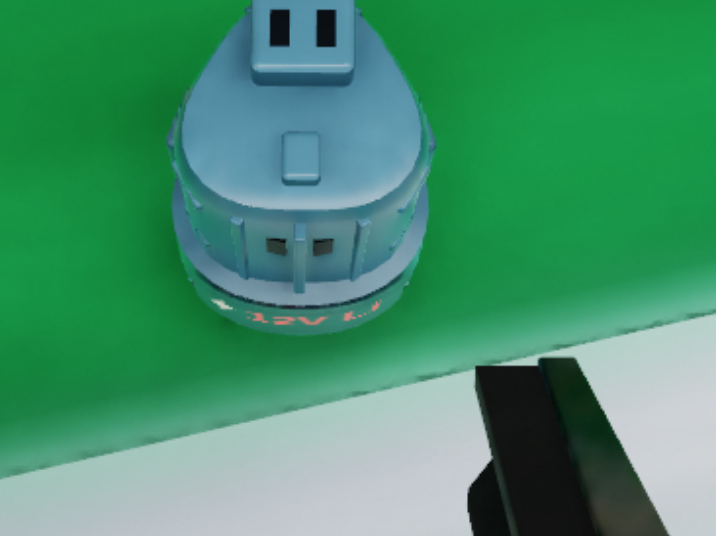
> distance from camera to the blue cylinder near x=257, y=135 in m?
0.199 metres
> The spot at pixel x=605, y=431 — depth in m?
0.153 metres
> Compare the depth of the spot at pixel x=394, y=182 and the spot at pixel x=364, y=315; which is closer to the camera?
The spot at pixel x=394, y=182
> Could you estimate how far the spot at pixel x=599, y=427 is from the camera in m?
0.154 metres
> Compute the depth of the spot at pixel x=486, y=421 in camera coordinates. Answer in m.
0.159 metres
